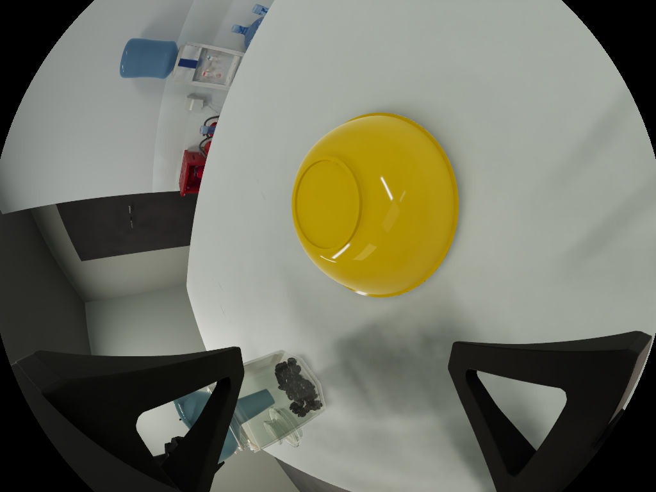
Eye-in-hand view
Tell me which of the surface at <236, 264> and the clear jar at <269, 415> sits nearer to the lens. Going with the clear jar at <269, 415>.
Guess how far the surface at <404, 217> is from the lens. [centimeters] Looks like 12.6 cm.
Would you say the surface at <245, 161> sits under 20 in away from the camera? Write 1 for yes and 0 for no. 1
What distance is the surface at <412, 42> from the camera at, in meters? Approximately 0.125 m.
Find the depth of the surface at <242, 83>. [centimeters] Roughly 33.5 cm.
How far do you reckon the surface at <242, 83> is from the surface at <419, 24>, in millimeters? Best guess: 339 mm.
